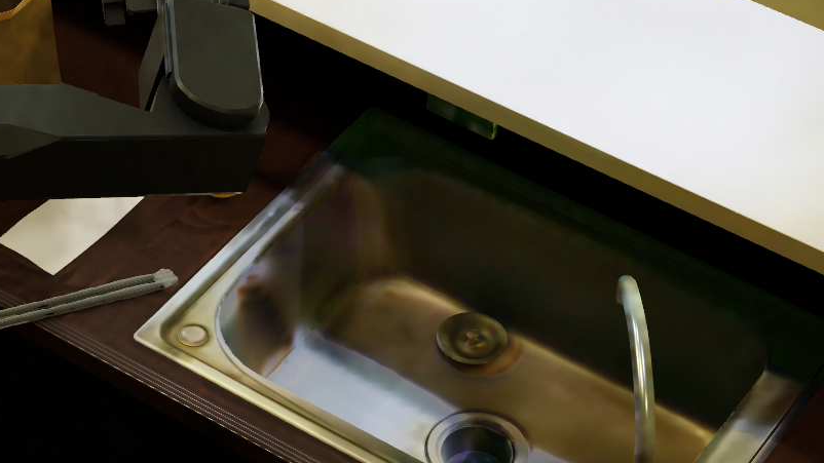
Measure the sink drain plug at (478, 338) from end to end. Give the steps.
Real span ~ 7.9 cm
Opposite edges: (436, 338), (507, 338)
Span in pixels = 507 - 436 = 71 px
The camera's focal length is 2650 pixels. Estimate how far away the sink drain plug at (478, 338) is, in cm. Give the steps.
Distance = focal length * real span / span in pixels = 2650 * 7.9 / 71 = 294.9 cm
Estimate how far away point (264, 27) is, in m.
3.07
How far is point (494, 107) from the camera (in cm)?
268.1
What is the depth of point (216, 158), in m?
2.27
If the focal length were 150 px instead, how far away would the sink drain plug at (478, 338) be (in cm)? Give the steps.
Distance = focal length * real span / span in pixels = 150 * 7.9 / 71 = 16.7 cm
